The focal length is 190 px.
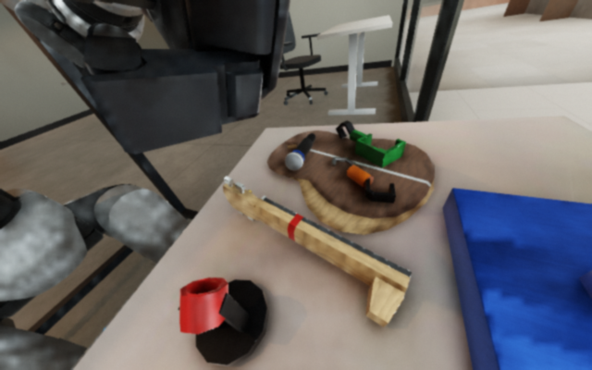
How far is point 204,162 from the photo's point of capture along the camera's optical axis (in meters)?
1.812

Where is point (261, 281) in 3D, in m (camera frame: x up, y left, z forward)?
(-0.071, 0.025, 0.141)

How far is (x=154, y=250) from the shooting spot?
1.163ft

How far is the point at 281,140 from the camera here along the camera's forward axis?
0.998 ft

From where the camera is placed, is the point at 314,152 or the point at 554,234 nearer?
the point at 554,234

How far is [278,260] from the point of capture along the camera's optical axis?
0.496 feet

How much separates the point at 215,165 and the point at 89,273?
3.400 feet

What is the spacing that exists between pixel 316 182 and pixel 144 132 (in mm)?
155

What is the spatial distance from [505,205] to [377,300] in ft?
0.360

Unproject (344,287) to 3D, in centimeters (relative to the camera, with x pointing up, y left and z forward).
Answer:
(-6.8, -3.3, 12.9)

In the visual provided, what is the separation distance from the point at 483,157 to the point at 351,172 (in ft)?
0.471

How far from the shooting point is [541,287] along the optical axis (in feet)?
0.305

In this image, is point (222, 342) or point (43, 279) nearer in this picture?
point (222, 342)

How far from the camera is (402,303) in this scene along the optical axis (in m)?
0.117

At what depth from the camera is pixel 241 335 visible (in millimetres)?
111

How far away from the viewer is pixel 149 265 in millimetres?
1046

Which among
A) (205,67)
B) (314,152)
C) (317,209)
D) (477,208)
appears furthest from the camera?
(314,152)
